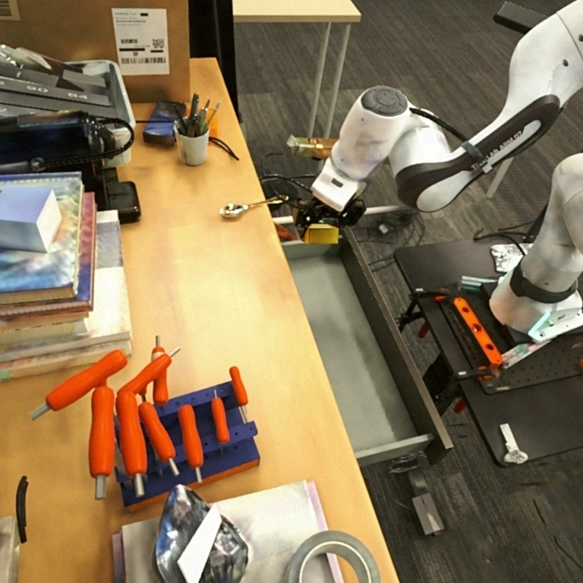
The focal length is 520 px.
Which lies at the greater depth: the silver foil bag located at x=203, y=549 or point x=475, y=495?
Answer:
point x=475, y=495
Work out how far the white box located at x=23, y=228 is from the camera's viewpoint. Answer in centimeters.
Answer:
71.1
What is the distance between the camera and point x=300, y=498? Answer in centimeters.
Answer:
67.7
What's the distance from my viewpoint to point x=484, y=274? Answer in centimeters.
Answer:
135.2
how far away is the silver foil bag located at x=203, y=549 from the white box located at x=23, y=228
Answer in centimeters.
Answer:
47.4
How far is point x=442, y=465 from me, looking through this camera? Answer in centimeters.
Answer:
179.3
